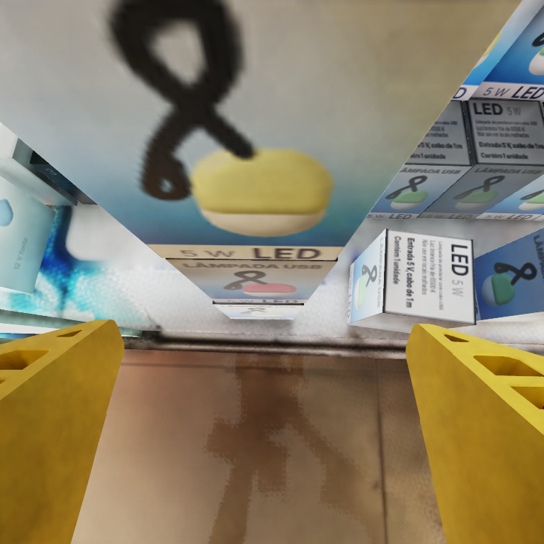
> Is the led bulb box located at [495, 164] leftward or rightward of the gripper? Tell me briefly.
The led bulb box located at [495, 164]? right.
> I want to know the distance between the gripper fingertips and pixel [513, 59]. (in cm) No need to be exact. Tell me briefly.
Around 26 cm, I'd say.
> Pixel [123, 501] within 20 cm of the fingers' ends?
No
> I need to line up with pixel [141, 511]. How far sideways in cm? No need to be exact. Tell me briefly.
Roughly 14 cm left for pixel [141, 511].
